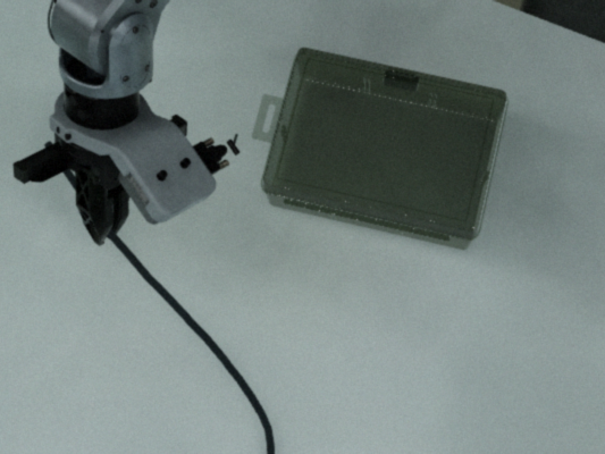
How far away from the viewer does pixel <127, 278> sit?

~98.2 centimetres

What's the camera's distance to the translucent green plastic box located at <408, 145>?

~94.1 centimetres

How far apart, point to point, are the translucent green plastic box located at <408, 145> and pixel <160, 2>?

~23.1 centimetres

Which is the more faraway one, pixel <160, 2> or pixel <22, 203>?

pixel <22, 203>

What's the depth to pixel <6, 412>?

~95.7 centimetres

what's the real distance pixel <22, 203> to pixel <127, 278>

~10.4 centimetres

